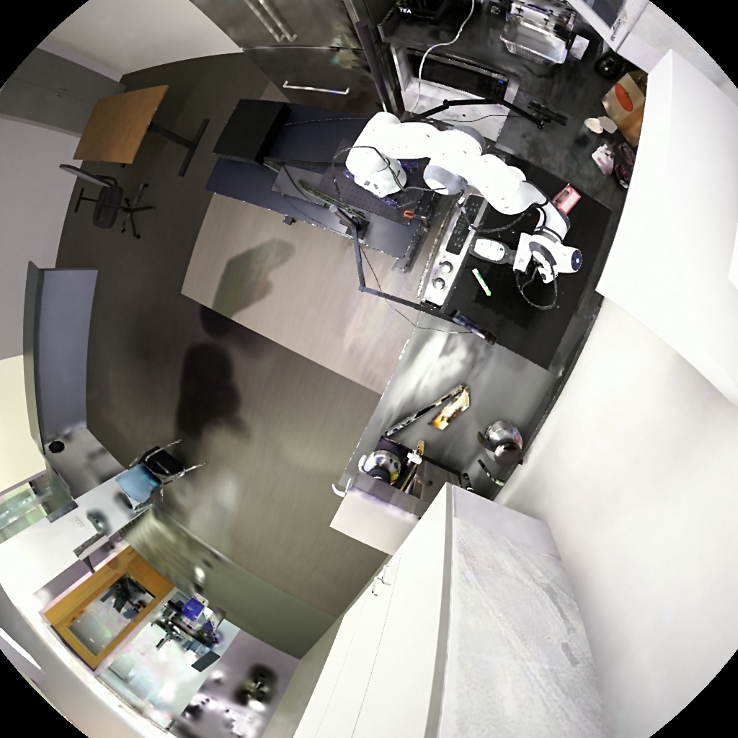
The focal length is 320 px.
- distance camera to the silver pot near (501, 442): 1.169 m.
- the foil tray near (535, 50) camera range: 0.864 m.
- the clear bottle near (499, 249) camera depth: 1.115 m.
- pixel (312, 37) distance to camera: 0.991 m.
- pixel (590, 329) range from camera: 1.050 m.
